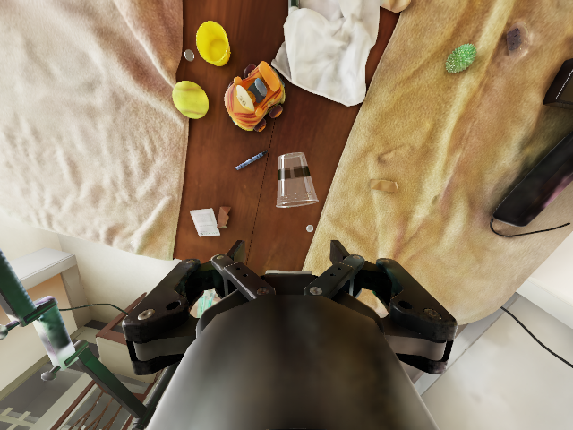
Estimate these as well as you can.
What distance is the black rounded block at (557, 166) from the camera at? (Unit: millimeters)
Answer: ~344 millimeters
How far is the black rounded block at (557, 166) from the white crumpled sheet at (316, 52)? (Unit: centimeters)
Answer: ~52.1 centimeters
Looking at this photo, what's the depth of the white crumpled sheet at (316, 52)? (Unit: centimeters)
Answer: ~33.3 centimeters
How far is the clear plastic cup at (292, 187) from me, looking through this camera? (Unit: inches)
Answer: ~14.0 inches
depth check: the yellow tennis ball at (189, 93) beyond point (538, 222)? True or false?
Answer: False
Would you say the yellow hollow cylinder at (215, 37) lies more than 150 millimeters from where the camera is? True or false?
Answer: True
